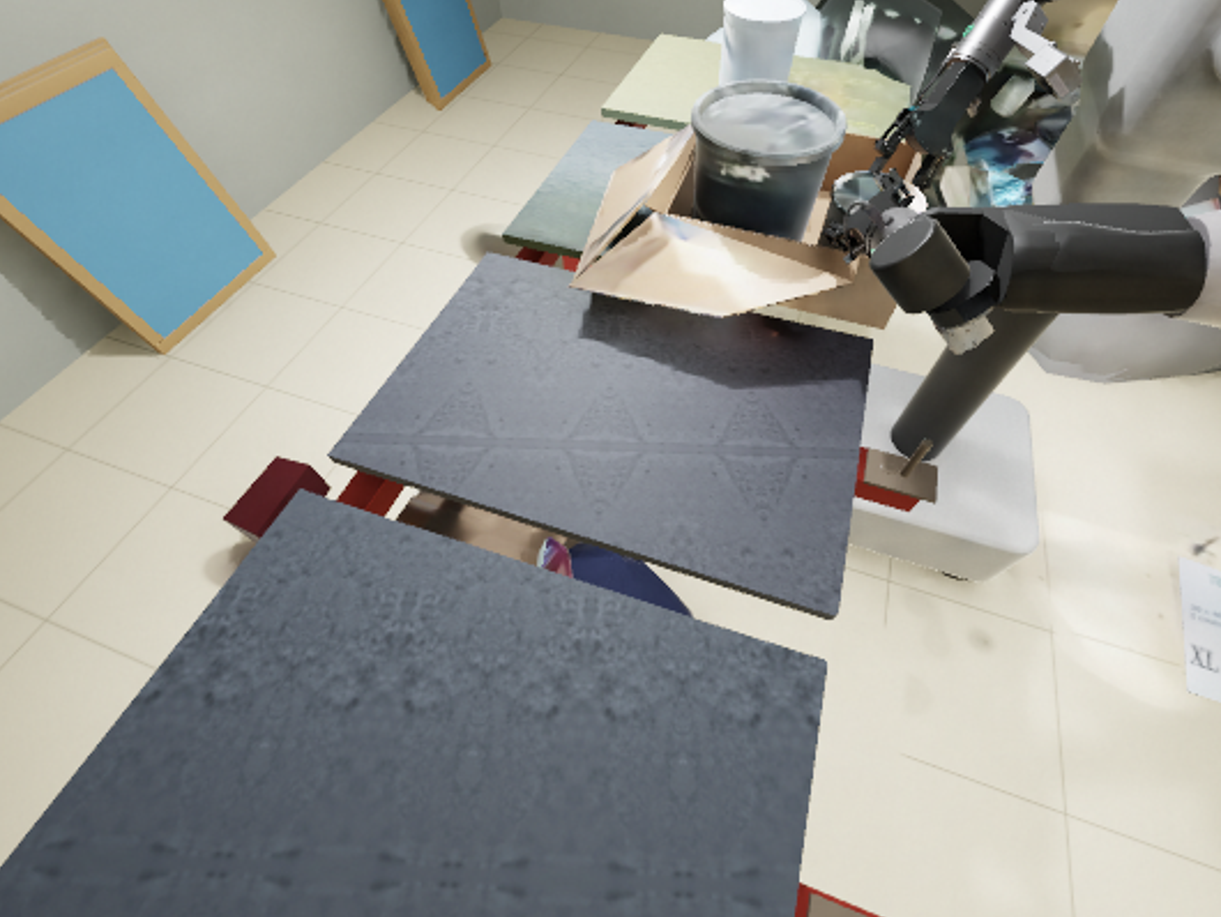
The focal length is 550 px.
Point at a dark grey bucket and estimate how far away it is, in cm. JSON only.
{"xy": [766, 148], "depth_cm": 67.9}
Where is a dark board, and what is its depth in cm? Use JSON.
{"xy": [577, 381], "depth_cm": 72.5}
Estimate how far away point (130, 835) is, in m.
0.449
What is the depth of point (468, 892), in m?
0.430
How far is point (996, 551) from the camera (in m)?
1.270
